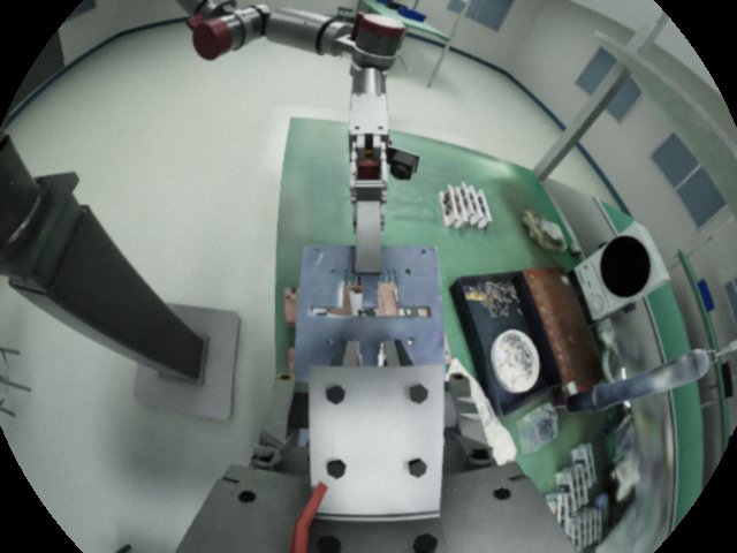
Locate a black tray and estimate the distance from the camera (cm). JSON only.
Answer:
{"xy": [507, 402], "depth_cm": 35.6}

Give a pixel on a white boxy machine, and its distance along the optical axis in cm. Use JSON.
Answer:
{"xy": [618, 263], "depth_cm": 39.0}

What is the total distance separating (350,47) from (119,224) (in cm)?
150.8

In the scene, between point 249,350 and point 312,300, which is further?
point 249,350

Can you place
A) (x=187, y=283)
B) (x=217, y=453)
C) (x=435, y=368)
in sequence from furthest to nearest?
(x=187, y=283), (x=217, y=453), (x=435, y=368)

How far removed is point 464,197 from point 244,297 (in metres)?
0.938

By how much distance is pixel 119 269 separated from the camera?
36.1 cm

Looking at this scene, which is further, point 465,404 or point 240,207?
point 240,207

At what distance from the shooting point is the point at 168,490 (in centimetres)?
60.6

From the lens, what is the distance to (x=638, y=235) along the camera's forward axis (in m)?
0.344

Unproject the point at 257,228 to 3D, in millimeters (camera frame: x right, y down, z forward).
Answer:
(-541, -233, 1245)

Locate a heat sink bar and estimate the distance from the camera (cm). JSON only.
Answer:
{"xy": [576, 454], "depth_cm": 32.6}

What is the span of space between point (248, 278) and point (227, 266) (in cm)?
11.8

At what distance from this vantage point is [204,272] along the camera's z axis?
1.069 meters

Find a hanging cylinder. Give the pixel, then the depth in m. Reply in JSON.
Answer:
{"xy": [635, 391], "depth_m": 0.214}

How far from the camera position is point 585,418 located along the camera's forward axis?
1.233ft

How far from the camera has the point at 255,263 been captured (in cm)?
115.8

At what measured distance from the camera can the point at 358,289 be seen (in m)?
0.351

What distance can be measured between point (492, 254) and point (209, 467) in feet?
3.726

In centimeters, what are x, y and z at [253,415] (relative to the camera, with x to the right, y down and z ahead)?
(-42.5, 51.5, 86.5)

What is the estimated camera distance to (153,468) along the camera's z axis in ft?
2.059
